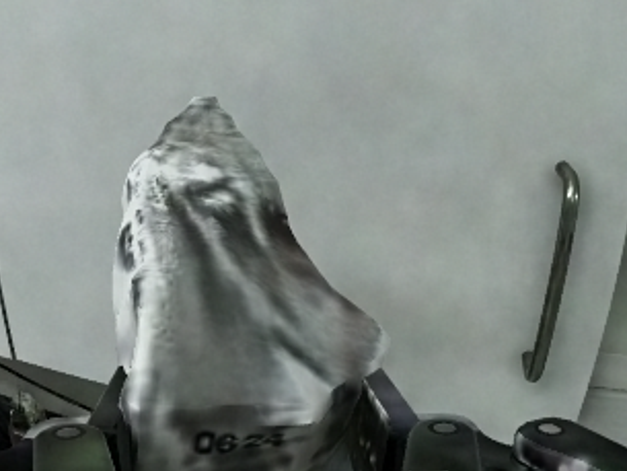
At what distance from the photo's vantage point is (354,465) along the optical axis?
0.400 ft

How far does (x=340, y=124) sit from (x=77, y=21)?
0.534ft

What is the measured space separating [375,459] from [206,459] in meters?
0.033

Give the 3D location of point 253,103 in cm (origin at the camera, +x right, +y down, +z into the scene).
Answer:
(-2.9, -6.7, 28.7)

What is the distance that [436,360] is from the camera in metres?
0.307

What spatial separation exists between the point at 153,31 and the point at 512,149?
0.193 metres

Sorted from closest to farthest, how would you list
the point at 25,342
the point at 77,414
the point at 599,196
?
the point at 599,196 → the point at 25,342 → the point at 77,414

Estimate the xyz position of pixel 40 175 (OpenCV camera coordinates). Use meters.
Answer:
(-0.173, -0.040, 0.336)

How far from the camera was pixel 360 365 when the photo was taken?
126 mm

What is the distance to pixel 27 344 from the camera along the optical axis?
1.276 ft

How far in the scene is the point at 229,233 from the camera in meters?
0.134

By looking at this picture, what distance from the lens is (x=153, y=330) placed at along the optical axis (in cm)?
10.8

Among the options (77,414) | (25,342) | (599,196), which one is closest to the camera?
(599,196)

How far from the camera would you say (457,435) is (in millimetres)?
90

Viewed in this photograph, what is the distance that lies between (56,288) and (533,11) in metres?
0.333

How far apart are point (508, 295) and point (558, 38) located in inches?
5.07

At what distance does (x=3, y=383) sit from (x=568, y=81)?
991 mm

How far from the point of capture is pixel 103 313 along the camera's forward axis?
1.173 feet

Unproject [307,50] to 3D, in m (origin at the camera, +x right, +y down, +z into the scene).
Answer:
(-0.002, -0.090, 0.271)

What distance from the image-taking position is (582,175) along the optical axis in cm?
25.7

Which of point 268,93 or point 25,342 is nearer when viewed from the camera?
point 268,93
